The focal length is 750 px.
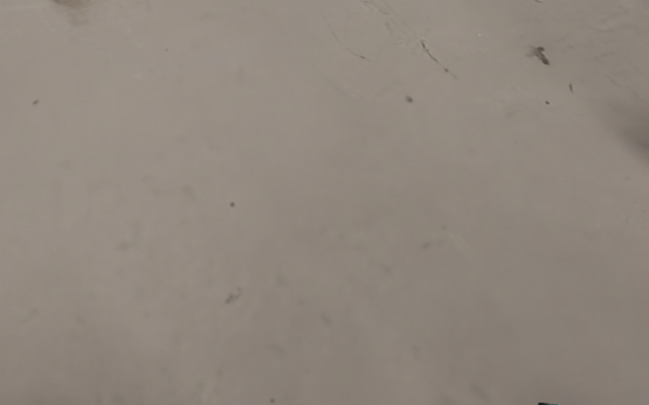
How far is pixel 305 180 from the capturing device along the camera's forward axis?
0.702 feet

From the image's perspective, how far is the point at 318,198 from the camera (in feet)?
0.690

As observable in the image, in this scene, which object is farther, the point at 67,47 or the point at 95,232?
the point at 67,47

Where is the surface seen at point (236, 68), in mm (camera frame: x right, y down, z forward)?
(-28, -43, 239)

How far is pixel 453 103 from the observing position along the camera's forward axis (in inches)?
9.41

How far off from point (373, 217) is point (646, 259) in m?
0.078

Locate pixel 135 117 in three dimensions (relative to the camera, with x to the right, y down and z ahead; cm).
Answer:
(-5.6, -2.5, 22.2)

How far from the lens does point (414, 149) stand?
225mm

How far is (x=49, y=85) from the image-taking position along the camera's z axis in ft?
0.744

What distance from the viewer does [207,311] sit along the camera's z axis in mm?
185

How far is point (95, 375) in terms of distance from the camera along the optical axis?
173mm

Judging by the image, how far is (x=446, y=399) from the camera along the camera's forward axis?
17.7cm

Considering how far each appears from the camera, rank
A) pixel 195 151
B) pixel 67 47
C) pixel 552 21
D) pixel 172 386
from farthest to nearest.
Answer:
pixel 552 21, pixel 67 47, pixel 195 151, pixel 172 386

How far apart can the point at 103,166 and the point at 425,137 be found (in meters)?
0.095

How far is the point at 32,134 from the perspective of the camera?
215 mm

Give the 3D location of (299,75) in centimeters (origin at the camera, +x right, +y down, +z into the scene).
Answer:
(-0.8, -4.1, 24.0)

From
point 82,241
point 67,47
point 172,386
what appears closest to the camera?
point 172,386

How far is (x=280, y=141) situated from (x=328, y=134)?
0.015 metres

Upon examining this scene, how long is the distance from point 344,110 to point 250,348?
8.6 centimetres

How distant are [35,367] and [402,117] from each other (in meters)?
0.126

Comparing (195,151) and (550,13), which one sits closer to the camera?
(195,151)

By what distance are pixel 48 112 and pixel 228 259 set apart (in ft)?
0.240

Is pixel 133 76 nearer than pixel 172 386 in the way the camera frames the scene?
No
